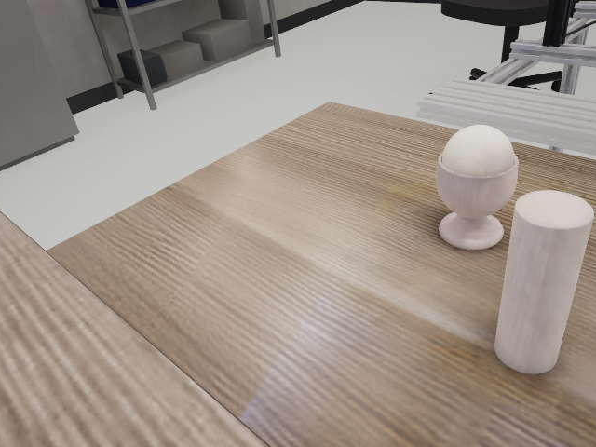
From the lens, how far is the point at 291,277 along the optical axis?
33.4 cm

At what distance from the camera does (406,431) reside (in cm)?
23.4

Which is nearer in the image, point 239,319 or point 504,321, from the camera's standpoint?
point 504,321

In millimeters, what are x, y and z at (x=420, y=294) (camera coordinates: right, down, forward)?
(76, 44, 307)

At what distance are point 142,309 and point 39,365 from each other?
0.217 m

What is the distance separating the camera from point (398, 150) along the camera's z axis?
0.466 metres

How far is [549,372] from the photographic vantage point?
252mm

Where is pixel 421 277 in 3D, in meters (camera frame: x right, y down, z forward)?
(0.080, 0.035, 0.320)

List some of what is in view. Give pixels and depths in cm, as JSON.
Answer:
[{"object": "wooden cylinder", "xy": [536, 230], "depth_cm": 20.6}, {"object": "wooden ball", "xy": [494, 150], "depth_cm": 29.7}, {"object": "wooden egg cup", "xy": [460, 227], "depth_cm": 34.0}]

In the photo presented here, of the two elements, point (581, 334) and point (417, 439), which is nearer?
point (417, 439)

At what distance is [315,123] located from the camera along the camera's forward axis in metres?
0.542

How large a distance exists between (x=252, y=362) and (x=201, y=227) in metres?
0.152

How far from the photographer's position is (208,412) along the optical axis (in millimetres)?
98

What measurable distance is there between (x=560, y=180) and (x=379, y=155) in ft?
0.493

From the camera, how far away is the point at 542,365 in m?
0.247

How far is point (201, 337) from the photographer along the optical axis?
0.298 m

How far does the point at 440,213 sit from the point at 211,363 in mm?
204
